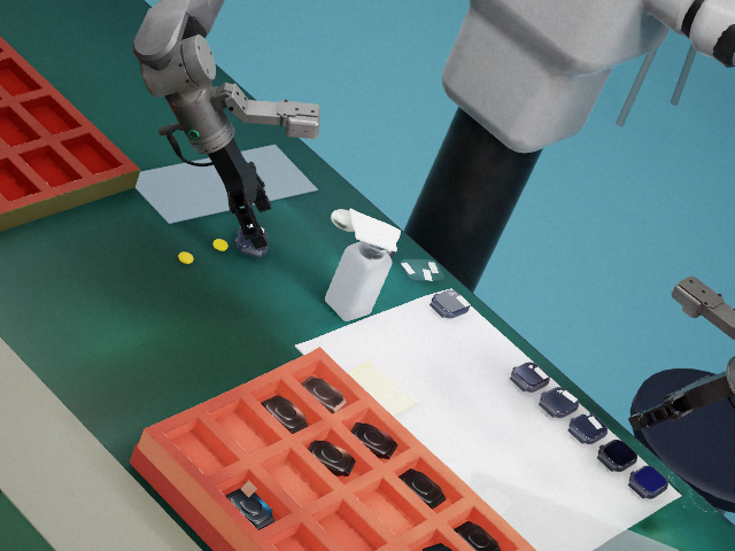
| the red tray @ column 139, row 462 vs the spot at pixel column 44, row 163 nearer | red tray @ column 139, row 462 |
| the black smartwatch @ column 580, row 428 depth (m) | 2.37 |
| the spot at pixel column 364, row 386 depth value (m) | 2.31 |
